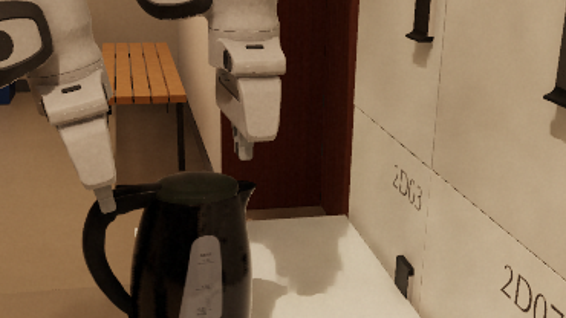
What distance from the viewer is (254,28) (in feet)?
3.031

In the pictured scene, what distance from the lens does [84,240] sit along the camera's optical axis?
3.109 feet

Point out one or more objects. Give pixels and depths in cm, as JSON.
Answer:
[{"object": "black electric kettle", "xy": [187, 269], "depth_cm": 93.1}, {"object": "locker door", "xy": [546, 147], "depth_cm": 77.5}]

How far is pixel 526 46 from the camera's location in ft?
2.648

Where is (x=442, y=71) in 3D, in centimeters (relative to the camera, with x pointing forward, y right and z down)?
(102.3, 21.0, -11.6)

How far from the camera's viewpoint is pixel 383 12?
124.8 cm

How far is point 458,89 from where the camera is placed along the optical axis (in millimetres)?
978

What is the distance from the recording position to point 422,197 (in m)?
1.107

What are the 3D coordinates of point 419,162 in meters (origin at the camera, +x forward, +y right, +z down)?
(1.114, 0.197, 0.006)

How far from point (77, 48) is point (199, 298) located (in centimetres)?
32.7

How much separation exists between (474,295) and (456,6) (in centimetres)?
36.0

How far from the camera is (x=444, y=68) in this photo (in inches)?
40.06

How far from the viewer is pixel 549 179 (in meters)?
0.771

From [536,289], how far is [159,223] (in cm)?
43.8

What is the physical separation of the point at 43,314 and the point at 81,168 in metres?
1.964
